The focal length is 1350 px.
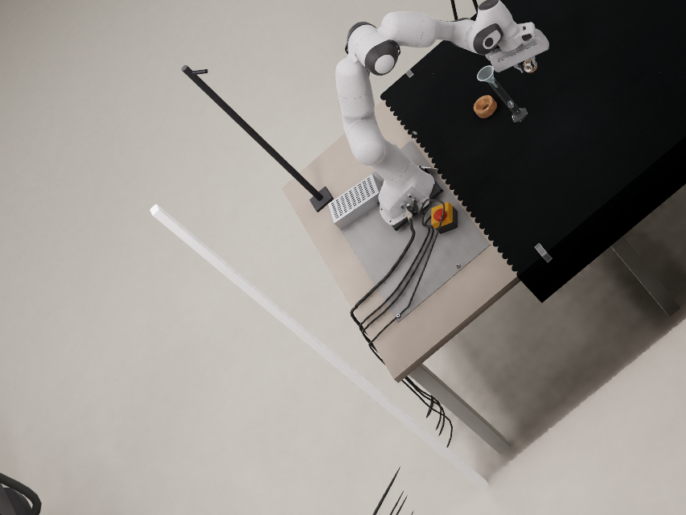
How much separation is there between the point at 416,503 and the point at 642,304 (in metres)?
1.069

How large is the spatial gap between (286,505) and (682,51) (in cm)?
225.8

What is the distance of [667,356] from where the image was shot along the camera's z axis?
4.565 metres

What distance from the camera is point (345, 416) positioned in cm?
529.2

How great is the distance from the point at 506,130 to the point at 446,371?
1.005 meters

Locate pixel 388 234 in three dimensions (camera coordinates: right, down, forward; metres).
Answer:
(0.156, -0.079, 4.687)

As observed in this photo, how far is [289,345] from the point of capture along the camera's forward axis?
18.711ft

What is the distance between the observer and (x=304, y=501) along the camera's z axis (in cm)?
517.5

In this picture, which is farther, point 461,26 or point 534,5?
point 534,5

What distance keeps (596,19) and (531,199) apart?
744mm

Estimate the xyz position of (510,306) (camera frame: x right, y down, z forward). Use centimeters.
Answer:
(63.1, 18.7, 509.8)

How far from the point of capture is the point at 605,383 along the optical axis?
4.653 m

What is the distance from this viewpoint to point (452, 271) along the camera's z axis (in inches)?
173.49

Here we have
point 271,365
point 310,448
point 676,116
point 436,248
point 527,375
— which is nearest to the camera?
point 676,116

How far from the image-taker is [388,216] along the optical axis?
4.688 metres

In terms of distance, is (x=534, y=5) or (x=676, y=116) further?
(x=534, y=5)

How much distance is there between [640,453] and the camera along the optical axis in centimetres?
442.2
